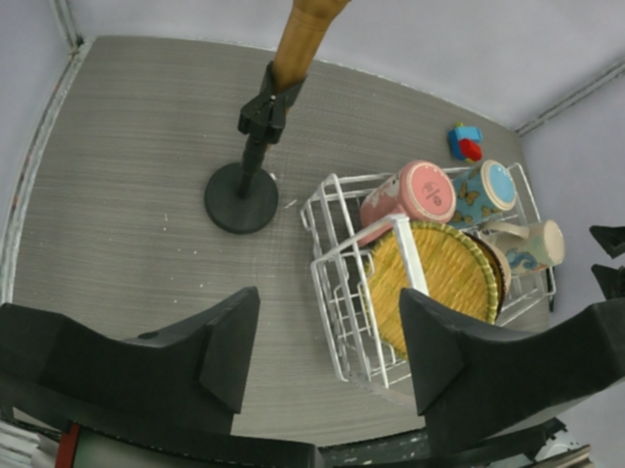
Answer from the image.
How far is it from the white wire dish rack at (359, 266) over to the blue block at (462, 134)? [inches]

18.1 in.

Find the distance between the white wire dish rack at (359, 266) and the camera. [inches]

12.8 in.

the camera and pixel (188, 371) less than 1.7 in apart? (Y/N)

N.

